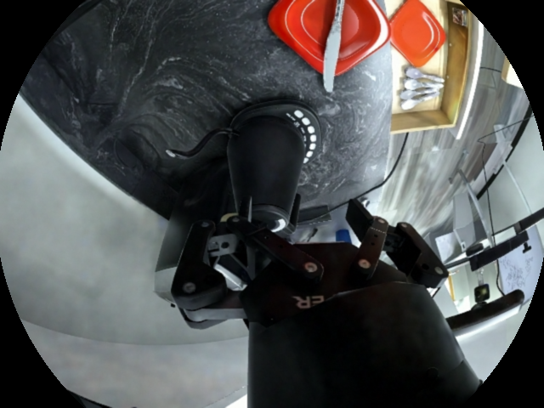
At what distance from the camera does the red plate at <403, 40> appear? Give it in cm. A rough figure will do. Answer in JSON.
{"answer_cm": 25}
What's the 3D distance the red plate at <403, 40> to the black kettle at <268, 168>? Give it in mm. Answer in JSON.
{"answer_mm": 462}
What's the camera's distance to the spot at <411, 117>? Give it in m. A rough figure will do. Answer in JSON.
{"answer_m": 0.41}
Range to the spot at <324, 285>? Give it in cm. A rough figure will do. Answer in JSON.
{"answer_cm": 7}
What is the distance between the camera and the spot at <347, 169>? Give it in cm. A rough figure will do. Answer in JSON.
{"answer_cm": 45}
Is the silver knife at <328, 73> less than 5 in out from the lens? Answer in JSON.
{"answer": false}
